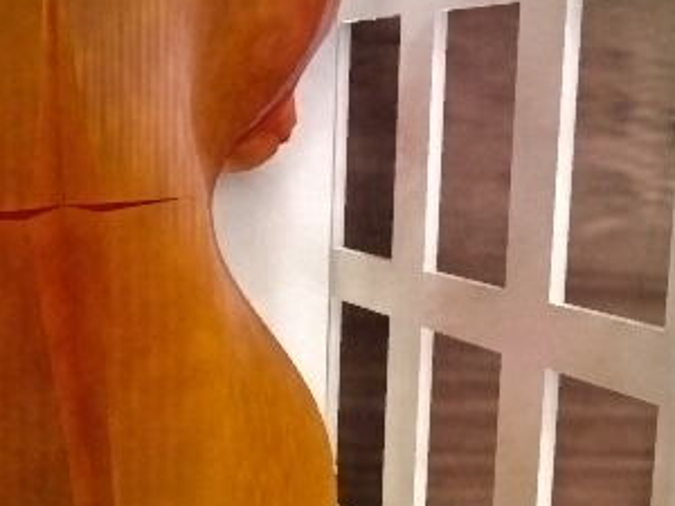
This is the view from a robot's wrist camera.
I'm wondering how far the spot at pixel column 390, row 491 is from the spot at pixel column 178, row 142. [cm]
Taking depth into account, the spot at pixel column 178, row 142 and the spot at pixel column 390, row 491 are 6.7 cm apart.
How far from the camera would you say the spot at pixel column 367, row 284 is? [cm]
Measured from the camera, the spot at pixel column 367, row 284 is 12.7 cm away.
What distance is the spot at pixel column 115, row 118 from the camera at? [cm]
The estimated depth of the spot at pixel column 115, row 118 from the camera is 6.5 cm.
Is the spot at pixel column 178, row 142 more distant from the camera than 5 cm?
yes
